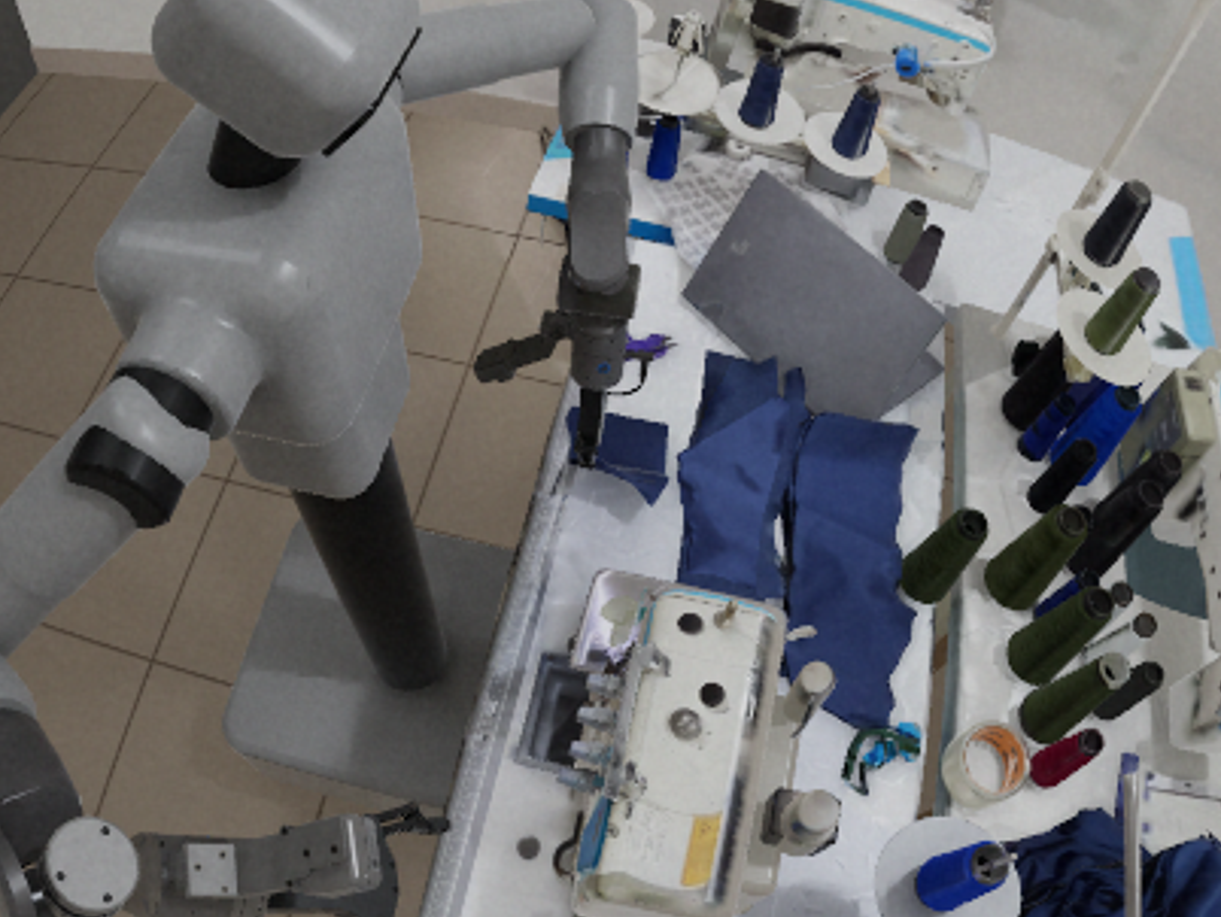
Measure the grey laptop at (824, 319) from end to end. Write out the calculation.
Physical size ≈ 34.9 cm
Opposite edges: (720, 232), (913, 393)
Size in pixels = √((913 − 720)² + (393 − 232)²) = 251 px
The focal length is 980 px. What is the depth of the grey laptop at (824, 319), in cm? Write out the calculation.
Distance from the camera = focal length × physical size ÷ size in pixels = 980 × 34.9 ÷ 251 = 136.3 cm
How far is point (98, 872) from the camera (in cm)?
48.4
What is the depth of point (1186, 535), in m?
1.170
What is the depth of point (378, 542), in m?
1.138
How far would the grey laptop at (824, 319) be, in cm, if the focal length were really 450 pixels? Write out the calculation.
Distance from the camera = focal length × physical size ÷ size in pixels = 450 × 34.9 ÷ 251 = 62.6 cm
